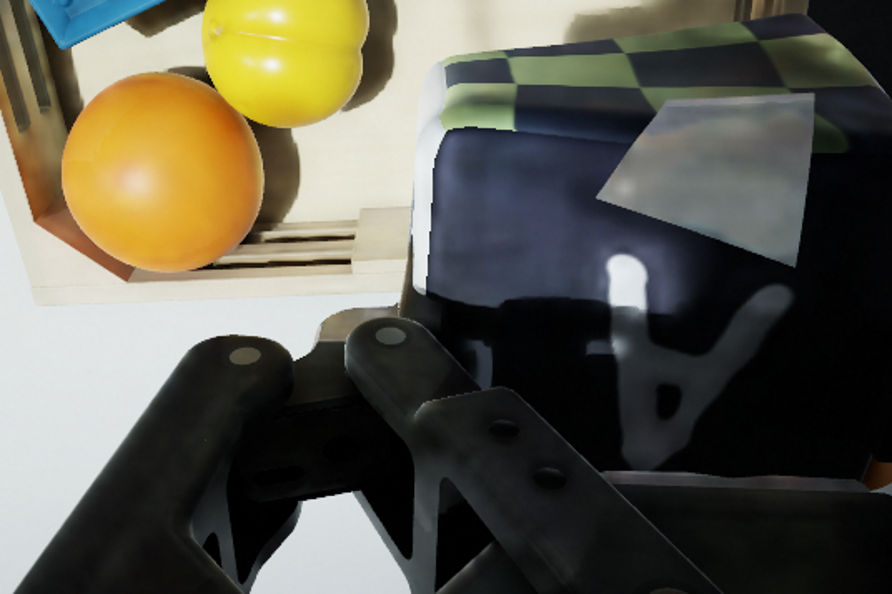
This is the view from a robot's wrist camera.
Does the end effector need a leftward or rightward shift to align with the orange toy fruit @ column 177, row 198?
Left for the orange toy fruit @ column 177, row 198.

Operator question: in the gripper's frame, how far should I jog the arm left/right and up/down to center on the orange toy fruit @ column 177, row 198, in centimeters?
The gripper should go 12.8 cm to the left and 4.0 cm down.

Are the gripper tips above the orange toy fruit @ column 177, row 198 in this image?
No.

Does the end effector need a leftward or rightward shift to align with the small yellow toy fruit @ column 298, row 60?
Left for the small yellow toy fruit @ column 298, row 60.

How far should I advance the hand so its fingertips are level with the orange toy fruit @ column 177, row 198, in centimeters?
Something like 13.2 cm.

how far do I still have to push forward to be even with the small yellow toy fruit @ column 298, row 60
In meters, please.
Something like 0.141 m.

